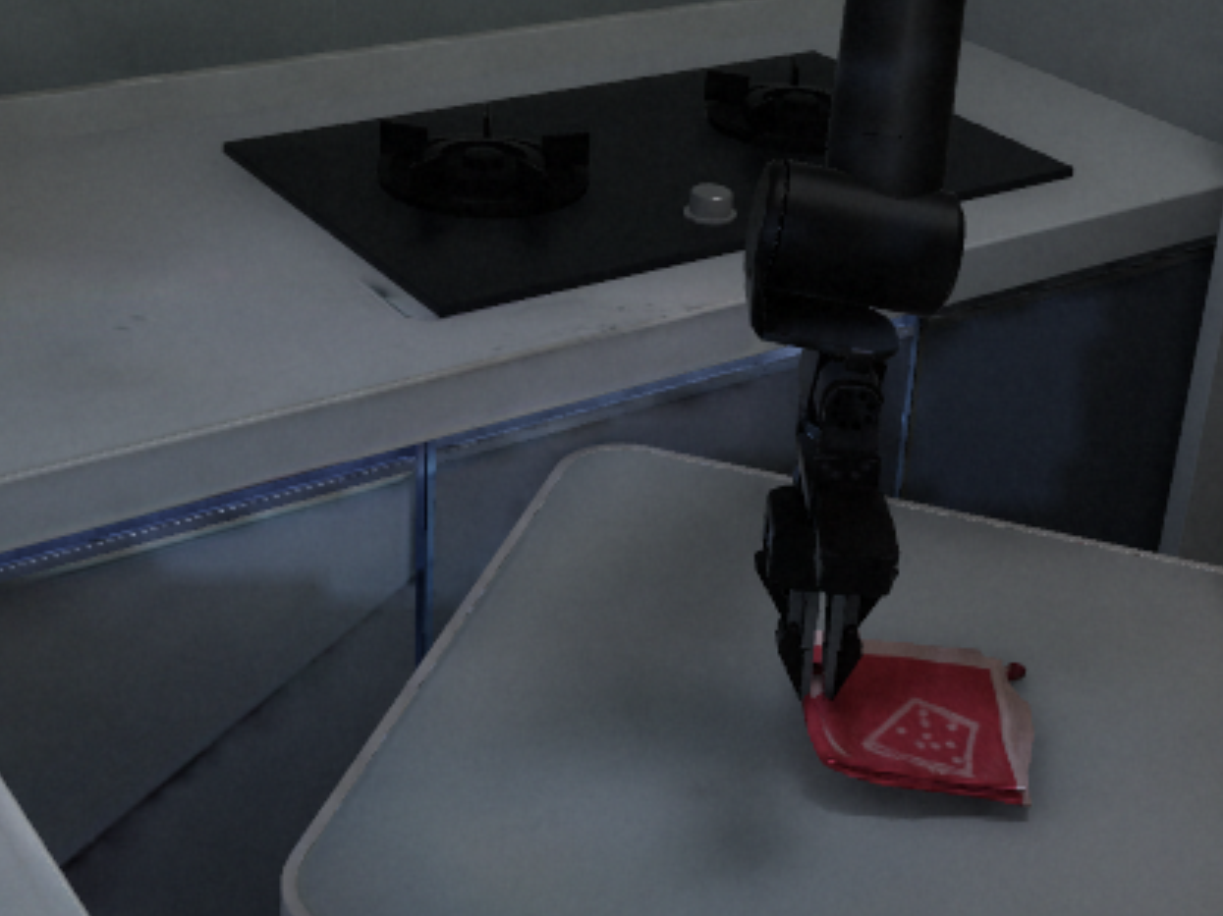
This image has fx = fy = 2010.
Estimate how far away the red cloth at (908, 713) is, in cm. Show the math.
Real size ≈ 16.0 cm
Endpoints: (801, 698), (1034, 732)
Size in pixels = √((1034 − 801)² + (732 − 698)²) = 235 px
Distance from the camera = focal length × real size ÷ size in pixels = 2010 × 16.0 ÷ 235 = 136.9 cm
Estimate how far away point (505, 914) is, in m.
1.160
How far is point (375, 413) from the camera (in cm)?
149.9
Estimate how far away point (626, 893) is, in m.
1.183
